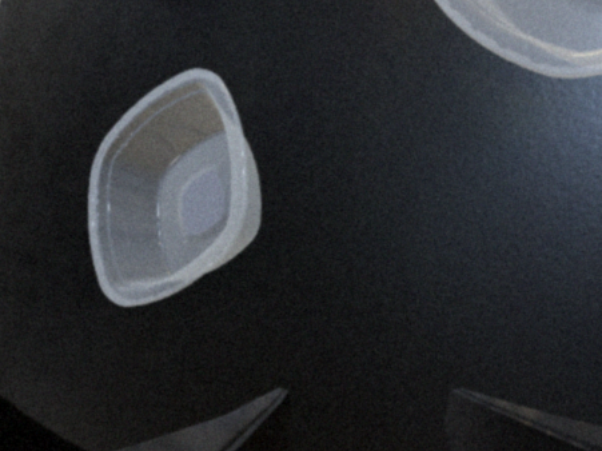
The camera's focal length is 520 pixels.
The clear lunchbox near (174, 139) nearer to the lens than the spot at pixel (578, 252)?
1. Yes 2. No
2.
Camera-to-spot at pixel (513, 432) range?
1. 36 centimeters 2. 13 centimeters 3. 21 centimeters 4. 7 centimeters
4.
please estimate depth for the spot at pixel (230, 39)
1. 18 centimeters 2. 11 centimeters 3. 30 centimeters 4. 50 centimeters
4.
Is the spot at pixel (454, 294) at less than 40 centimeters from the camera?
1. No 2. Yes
2.
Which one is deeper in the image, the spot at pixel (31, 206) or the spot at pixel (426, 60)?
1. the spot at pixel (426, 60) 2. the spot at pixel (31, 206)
2.
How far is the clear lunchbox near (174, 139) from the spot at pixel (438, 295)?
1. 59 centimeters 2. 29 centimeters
2.
